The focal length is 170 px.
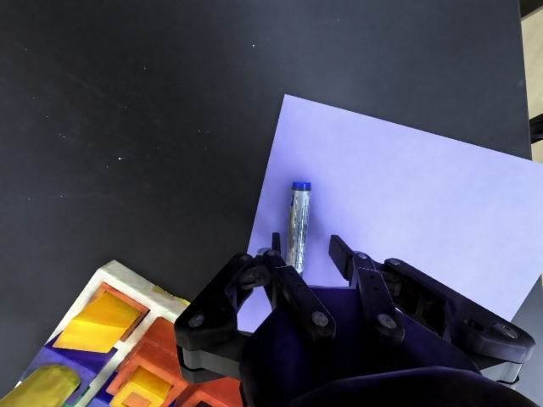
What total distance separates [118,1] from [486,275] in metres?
0.441

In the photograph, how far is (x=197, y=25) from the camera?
0.136 m

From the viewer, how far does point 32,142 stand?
0.505 ft

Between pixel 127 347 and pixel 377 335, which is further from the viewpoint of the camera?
pixel 127 347

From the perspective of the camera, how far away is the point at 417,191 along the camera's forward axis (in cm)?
16.5

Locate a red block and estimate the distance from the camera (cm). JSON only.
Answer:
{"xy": [169, 365], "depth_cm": 15.1}

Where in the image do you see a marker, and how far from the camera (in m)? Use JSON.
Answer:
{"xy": [293, 239], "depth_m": 0.156}

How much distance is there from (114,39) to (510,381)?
31.2cm

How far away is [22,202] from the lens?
0.544 ft

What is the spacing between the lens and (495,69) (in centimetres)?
14.6

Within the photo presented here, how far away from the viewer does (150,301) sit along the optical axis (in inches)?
6.75

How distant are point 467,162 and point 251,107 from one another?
0.700 ft

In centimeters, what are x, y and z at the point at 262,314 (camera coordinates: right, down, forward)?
(-1.0, 13.0, 19.4)

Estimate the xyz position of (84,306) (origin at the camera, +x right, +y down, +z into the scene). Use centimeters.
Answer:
(-19.4, 10.7, 17.2)

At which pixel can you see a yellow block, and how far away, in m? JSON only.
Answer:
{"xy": [107, 326], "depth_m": 0.151}

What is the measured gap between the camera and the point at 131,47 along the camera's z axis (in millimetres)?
139

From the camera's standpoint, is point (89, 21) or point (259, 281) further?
point (89, 21)

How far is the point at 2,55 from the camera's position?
0.139 m

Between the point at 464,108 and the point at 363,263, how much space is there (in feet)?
0.584

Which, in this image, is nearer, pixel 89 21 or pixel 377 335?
pixel 377 335
